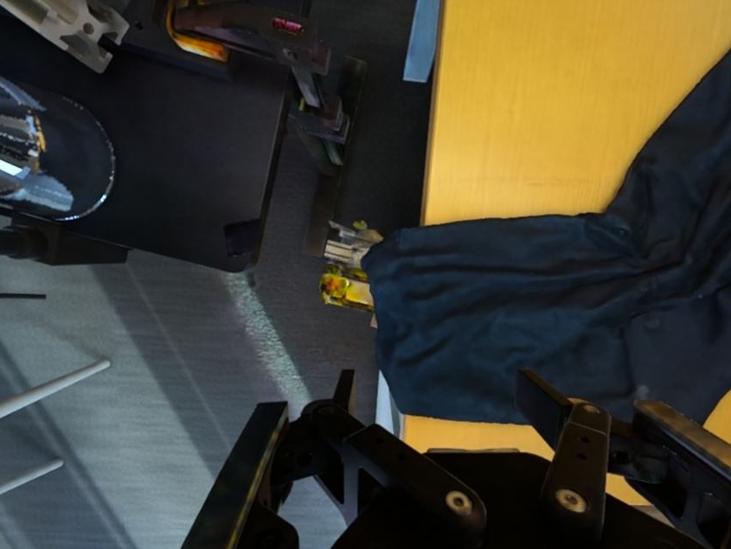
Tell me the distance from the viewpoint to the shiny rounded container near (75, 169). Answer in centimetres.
Approx. 22.0 centimetres.
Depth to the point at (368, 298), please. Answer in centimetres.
Approx. 68.0 centimetres.
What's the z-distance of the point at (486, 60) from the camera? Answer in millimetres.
Approx. 263 millimetres.
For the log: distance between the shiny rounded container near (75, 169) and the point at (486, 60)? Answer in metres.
Approx. 0.332 metres.
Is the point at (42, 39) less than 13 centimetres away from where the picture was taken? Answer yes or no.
No.
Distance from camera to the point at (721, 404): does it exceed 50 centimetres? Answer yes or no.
No.
